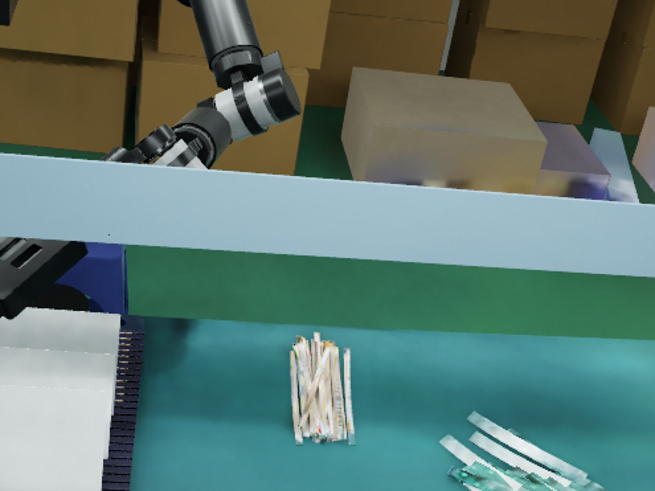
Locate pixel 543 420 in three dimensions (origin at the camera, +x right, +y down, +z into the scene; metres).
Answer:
(0.343, 0.278, 1.760)

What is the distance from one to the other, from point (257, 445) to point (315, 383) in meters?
0.168

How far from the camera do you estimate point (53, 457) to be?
142.5 centimetres

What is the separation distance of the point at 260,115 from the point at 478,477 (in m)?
0.606

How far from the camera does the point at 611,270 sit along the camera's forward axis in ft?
3.951

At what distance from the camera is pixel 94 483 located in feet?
4.745

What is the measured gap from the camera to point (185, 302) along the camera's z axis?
127.58 inches

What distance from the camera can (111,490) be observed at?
1.474m

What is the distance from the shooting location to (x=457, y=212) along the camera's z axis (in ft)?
3.745

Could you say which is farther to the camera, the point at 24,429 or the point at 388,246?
the point at 24,429

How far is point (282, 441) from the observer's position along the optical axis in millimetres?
1625

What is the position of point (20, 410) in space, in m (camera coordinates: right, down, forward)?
(-0.378, 0.204, 1.393)

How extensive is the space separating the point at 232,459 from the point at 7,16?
79.8 cm

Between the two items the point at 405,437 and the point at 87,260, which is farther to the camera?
the point at 87,260

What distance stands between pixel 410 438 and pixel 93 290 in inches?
44.83

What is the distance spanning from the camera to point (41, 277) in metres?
1.234

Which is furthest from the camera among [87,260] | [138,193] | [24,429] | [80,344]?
[87,260]

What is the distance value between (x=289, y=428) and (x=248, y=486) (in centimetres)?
14.4

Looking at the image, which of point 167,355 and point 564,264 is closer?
point 564,264

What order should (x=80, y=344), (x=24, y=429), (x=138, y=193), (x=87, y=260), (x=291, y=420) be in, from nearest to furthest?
(x=138, y=193) → (x=24, y=429) → (x=80, y=344) → (x=291, y=420) → (x=87, y=260)

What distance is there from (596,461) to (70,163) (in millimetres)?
993

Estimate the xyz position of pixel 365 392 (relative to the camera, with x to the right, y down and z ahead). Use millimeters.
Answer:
(61, 232, 1756)

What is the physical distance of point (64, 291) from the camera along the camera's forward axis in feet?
8.134
